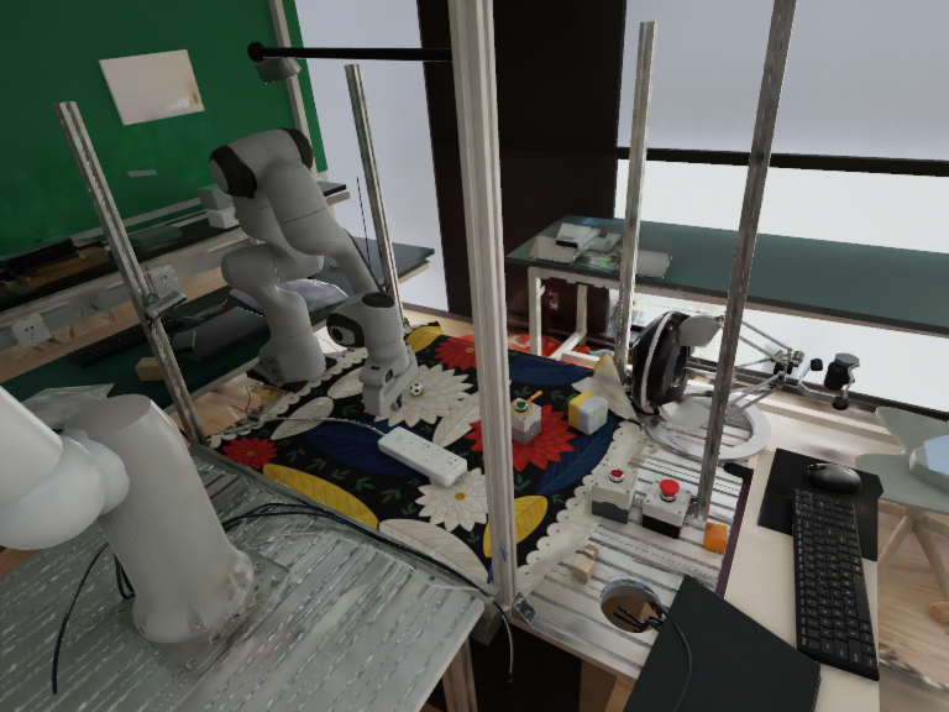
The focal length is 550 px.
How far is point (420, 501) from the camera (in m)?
1.183
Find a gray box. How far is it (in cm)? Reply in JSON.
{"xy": [529, 430], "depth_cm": 130.8}
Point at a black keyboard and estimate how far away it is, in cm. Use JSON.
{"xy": [844, 595], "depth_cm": 91.0}
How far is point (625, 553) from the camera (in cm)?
104.4
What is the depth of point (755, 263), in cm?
212.4
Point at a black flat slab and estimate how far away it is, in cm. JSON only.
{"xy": [749, 663], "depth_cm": 82.4}
